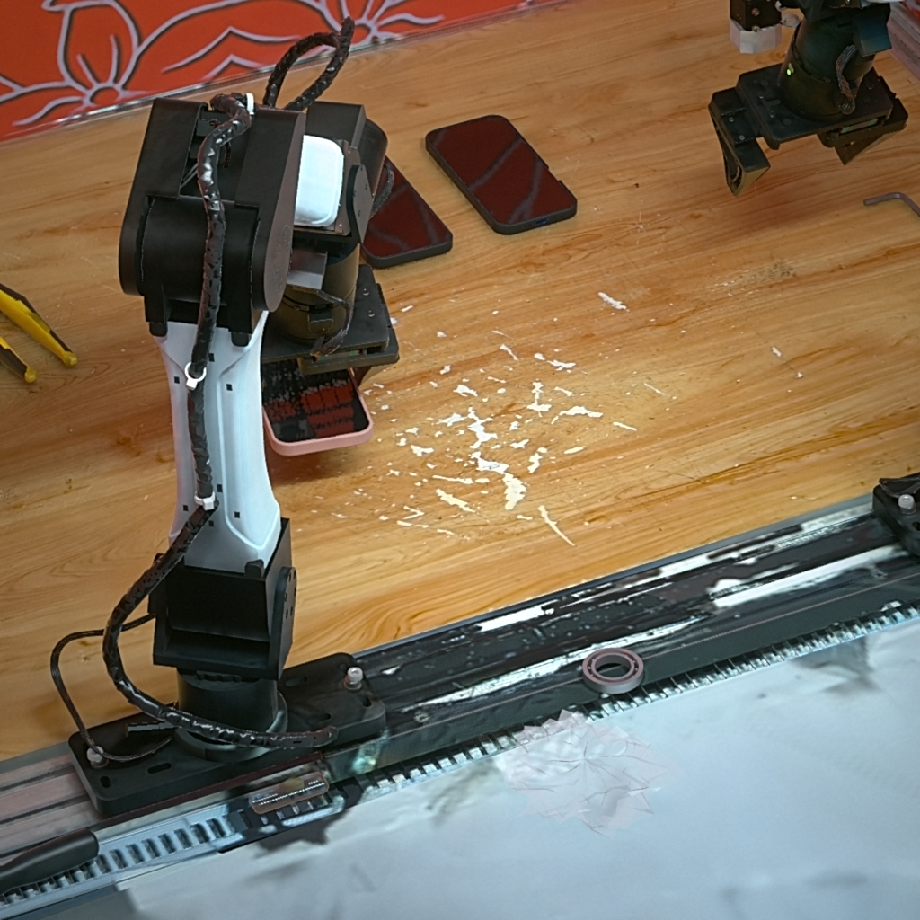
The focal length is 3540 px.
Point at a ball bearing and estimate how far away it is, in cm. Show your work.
Pixel: (634, 676)
Opposite edges: (582, 670), (643, 670)
Size in the image = 643 - 582 = 61 px
True size: about 4.1 cm
Distance from the camera = focal length * true size / size in the image = 3540 * 4.1 / 61 = 237.9 cm
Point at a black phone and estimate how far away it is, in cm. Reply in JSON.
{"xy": [521, 189], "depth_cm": 283.8}
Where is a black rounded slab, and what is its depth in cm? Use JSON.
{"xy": [463, 189], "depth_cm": 284.2}
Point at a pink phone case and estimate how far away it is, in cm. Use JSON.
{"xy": [327, 443], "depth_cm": 251.7}
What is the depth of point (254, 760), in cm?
230.9
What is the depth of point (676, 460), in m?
2.578
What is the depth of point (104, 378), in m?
2.664
